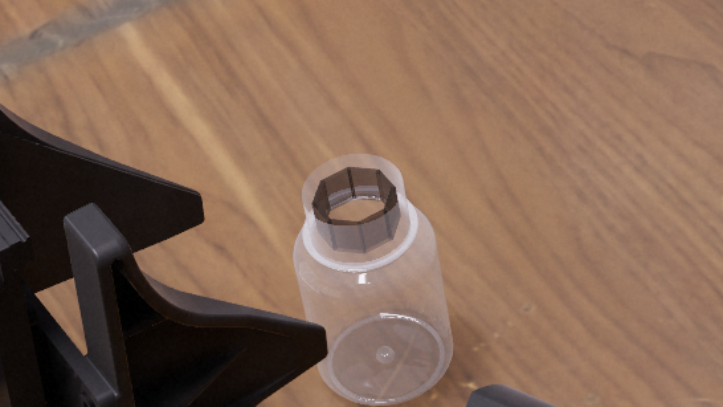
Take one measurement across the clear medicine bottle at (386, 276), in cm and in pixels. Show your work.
True size ≈ 4.5 cm
Edges: (300, 291), (440, 267)
Size in pixels = √((440 - 300)² + (291 - 267)²) = 142 px
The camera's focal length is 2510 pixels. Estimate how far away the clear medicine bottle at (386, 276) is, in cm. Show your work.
Depth = focal length · true size / size in pixels = 2510 · 4.5 / 142 = 79.5 cm
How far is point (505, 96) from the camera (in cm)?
91.3
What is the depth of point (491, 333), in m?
0.829
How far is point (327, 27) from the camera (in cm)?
95.8
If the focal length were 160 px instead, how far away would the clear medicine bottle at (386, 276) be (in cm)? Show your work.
Depth = focal length · true size / size in pixels = 160 · 4.5 / 142 = 5.1 cm
